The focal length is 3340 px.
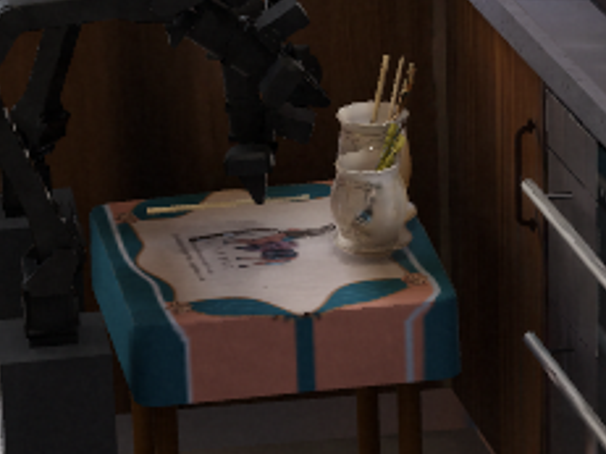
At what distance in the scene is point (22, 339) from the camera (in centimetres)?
419.6

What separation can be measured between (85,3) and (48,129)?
1.725ft

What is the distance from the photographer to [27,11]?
402.5cm

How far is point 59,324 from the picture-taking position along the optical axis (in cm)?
416.8

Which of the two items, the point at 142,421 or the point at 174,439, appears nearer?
the point at 174,439

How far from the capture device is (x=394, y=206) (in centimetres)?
437.8

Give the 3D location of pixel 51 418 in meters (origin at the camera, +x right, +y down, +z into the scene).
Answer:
(-0.314, 0.238, 4.163)

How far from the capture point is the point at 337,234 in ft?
14.564

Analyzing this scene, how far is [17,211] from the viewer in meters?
4.593

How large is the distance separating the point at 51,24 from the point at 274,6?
0.921 ft

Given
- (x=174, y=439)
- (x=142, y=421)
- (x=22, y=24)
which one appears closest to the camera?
(x=22, y=24)

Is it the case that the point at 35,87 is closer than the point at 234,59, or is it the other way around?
the point at 234,59

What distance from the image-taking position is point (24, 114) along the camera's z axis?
452.9 centimetres

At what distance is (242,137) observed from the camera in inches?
171.31

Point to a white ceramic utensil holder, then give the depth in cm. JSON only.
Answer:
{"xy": [365, 200], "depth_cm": 436.4}

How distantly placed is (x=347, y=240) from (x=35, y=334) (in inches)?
18.71

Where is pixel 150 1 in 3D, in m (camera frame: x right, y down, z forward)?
(-0.183, -0.272, 4.025)

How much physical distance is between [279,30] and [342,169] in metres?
0.346
